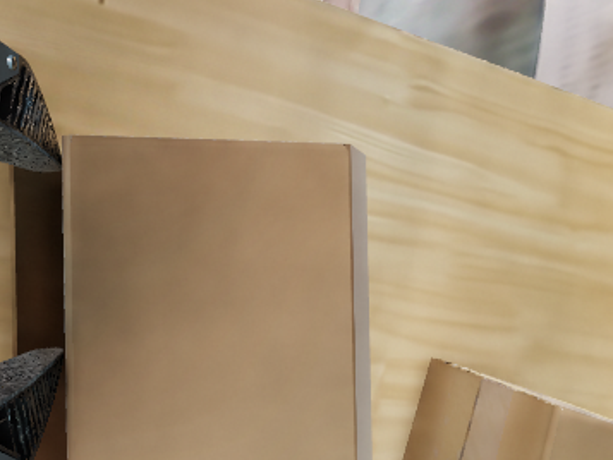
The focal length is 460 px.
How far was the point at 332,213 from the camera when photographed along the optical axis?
0.657 ft

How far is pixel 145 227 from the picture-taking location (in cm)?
16.3

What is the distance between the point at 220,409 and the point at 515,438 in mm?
184

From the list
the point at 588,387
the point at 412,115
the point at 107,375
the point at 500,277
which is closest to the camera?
the point at 107,375

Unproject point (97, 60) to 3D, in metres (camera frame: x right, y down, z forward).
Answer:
(-0.116, -0.094, 0.238)

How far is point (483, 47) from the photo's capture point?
28.68 inches

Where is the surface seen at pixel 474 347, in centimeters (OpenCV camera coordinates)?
(11.7, 8.5, 37.2)

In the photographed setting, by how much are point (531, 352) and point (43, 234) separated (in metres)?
0.36

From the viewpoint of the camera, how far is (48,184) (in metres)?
0.21

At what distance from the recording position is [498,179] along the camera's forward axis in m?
0.38

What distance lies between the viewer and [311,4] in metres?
0.30

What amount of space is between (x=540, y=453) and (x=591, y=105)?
0.939ft

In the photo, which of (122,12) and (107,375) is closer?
(107,375)

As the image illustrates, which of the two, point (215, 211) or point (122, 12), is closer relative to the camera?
point (215, 211)

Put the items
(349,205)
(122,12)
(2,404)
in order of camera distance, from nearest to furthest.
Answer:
(2,404) → (349,205) → (122,12)

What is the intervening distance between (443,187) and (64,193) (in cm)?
27.3

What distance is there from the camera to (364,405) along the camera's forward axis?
0.761 feet

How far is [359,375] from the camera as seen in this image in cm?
21.9

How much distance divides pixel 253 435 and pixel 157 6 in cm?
23.0

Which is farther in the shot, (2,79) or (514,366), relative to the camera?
(514,366)

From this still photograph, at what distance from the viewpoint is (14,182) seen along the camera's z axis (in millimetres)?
187

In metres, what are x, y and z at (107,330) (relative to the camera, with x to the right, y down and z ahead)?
(-0.072, 0.036, 0.157)
